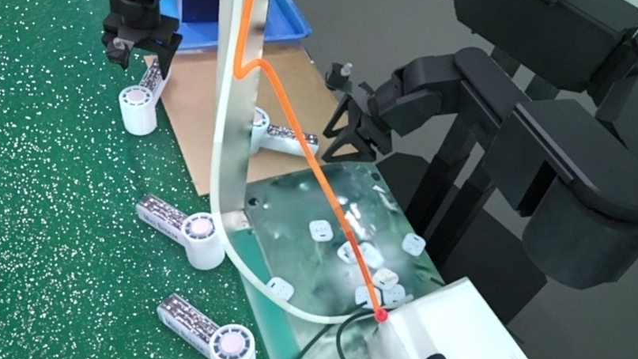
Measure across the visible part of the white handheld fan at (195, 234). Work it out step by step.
Physical span ≈ 14.8 cm
Opposite edges: (150, 193), (222, 259)
Apparent span = √((222 − 150)² + (259 − 193)²) = 98 px
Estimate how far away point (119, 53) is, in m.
0.742
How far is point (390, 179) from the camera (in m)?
1.628
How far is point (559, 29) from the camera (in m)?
0.759
